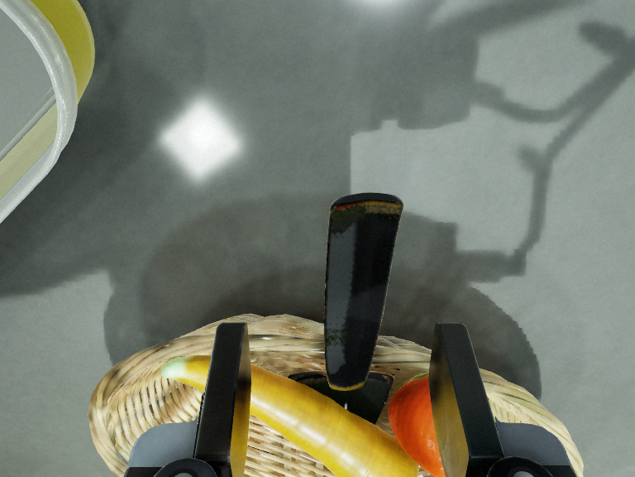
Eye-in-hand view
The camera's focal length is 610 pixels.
In three-dimensional space, how far apart are the black spoon @ column 356, row 330 and the point at column 484, row 229 (millimeters)?
=> roughly 97 millimetres
Would you say the black spoon @ column 356, row 330 sits under 270 millimetres away from the camera?
=> yes
From the camera, how far is the point at column 563, row 429 (millimeters)?
=> roughly 261 millimetres
Please determine whether the point at column 625, row 304 is closer to the camera than the point at column 623, row 120.
=> no
Which is nearer to the camera, would you say: the point at column 360, row 156 or the point at column 199, row 324?
=> the point at column 360, row 156
I'd like the distance from the camera to the point at column 484, row 229. [millimeters]
=> roughly 278 millimetres
How far into the scene is the point at column 589, row 349, counting from the camera (millimeters)?
=> roughly 318 millimetres
